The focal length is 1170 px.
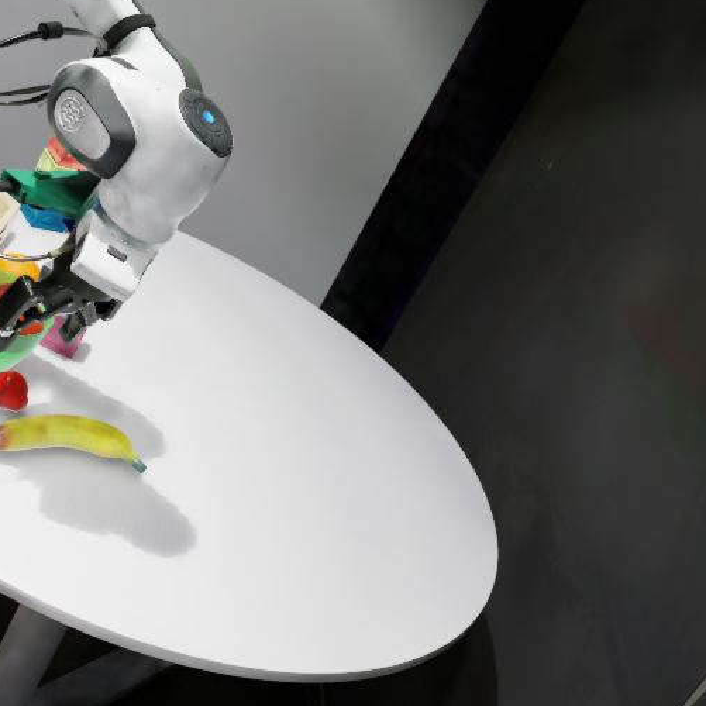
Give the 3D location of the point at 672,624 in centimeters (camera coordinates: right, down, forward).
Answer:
(38.4, 32.6, 142.3)

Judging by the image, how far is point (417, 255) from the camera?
2.654 meters

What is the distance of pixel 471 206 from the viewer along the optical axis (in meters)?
2.566

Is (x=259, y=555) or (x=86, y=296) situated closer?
(x=86, y=296)

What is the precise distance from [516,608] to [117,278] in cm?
93.3

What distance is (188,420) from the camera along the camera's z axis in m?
1.472

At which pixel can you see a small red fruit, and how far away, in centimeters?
[16, 386], 127.4 centimeters

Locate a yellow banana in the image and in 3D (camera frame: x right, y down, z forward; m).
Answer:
(68, 433), at (-0.312, 0.088, 1.272)

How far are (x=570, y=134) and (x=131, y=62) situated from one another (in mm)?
1283

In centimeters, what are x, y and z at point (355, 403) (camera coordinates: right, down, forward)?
(0.4, 7.6, 174.9)

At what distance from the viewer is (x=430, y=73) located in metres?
2.442

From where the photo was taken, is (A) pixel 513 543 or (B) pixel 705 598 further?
(A) pixel 513 543

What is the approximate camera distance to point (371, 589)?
4.455ft

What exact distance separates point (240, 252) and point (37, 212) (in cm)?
91.1

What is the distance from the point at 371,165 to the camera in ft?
8.287

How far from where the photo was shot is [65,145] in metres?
1.092

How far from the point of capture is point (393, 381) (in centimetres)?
188.7

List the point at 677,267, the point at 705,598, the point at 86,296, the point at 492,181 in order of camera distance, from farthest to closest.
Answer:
the point at 492,181
the point at 677,267
the point at 705,598
the point at 86,296

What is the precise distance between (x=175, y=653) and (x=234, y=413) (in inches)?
18.94
